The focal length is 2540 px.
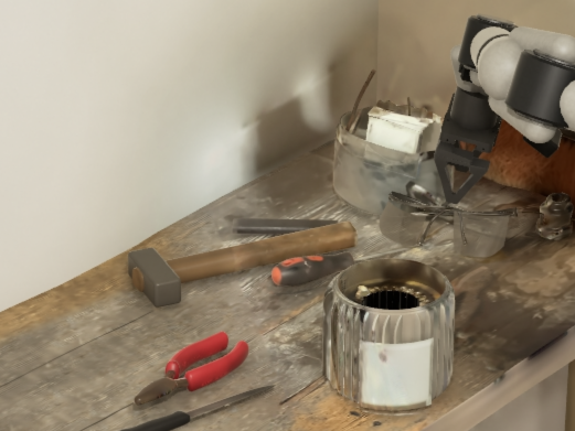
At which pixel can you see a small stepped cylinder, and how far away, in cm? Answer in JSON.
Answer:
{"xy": [560, 222], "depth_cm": 322.4}

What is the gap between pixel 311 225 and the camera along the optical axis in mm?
3245

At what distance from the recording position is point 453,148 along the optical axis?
3.08 meters

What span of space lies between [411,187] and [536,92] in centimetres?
62.1

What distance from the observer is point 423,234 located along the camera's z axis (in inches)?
126.21

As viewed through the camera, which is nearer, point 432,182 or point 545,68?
point 545,68

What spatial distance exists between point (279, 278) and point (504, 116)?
0.48 meters

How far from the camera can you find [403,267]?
2926 millimetres

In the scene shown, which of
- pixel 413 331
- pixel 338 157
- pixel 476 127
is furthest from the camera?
pixel 338 157

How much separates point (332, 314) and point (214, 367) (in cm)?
15.7

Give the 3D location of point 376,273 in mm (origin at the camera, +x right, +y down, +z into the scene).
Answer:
(103, 68, 2931)

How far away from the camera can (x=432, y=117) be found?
328.2 cm

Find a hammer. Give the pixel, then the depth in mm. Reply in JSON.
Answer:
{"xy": [148, 275], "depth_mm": 3088}

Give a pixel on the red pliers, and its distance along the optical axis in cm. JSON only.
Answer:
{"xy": [182, 356], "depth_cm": 292.2}

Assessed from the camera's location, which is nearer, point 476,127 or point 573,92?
point 573,92

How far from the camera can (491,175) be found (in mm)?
3331

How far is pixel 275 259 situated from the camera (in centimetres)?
316.7

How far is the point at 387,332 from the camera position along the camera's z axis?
2817mm

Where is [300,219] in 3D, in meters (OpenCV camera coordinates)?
(0.017, 0.006, 3.259)

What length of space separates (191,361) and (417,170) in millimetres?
476

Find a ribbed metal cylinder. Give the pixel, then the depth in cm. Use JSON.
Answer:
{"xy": [398, 337], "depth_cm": 281.8}
